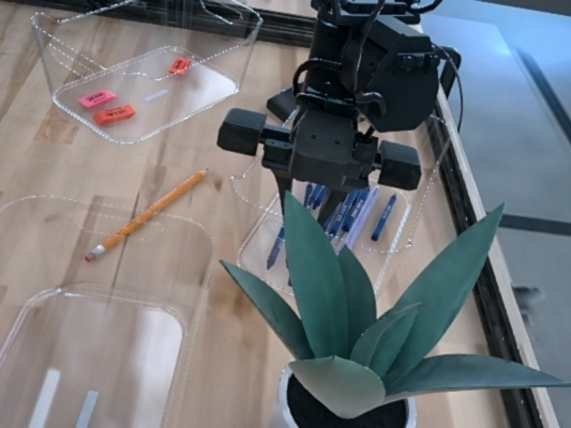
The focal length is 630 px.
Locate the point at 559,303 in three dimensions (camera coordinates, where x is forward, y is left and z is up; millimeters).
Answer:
(1909, -828, -270)

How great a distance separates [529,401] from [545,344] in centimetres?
135.8

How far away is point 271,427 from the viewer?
47.1 cm

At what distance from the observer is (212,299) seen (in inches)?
23.44

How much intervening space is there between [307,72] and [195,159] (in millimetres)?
240

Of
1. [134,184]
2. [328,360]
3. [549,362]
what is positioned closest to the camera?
[328,360]

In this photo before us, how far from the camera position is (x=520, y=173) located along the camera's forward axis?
2.397 metres

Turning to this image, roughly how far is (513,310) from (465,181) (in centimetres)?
21.0

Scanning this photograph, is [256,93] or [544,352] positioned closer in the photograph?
[256,93]

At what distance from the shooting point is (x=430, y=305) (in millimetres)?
425

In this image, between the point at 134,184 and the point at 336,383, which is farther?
the point at 134,184

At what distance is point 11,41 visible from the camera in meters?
0.875

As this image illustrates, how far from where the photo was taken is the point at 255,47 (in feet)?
3.204

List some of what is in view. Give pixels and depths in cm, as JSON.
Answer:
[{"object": "orange pencil", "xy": [167, 199], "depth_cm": 67.7}, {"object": "purple pen", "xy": [355, 233], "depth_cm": 67.6}, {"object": "clear bin", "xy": [134, 41], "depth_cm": 87.0}, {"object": "blue crayon", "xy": [389, 204], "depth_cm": 72.4}, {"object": "green plant", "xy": [342, 386], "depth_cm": 31.7}]

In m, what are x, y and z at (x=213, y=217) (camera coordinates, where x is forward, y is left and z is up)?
(0.678, 0.077, -0.004)

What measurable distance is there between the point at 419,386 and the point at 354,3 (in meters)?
0.282

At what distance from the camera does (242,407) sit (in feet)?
1.695

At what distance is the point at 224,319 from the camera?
1.902ft
